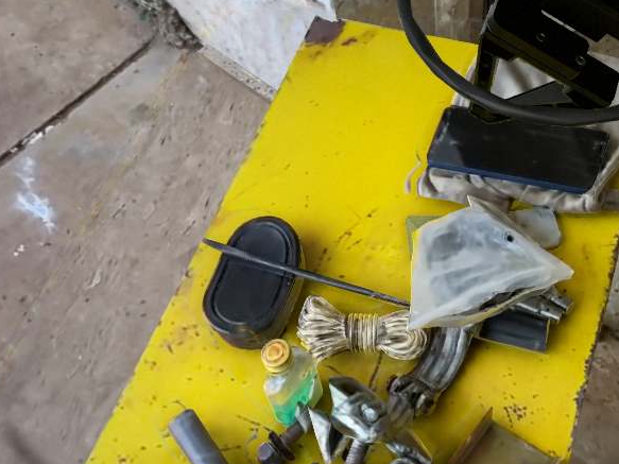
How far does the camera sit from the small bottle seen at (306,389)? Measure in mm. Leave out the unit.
687

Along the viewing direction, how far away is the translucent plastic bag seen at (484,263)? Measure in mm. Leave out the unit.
657

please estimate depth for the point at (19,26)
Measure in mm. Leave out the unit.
1846

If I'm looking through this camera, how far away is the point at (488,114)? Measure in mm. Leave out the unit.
468

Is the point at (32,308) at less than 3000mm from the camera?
Yep

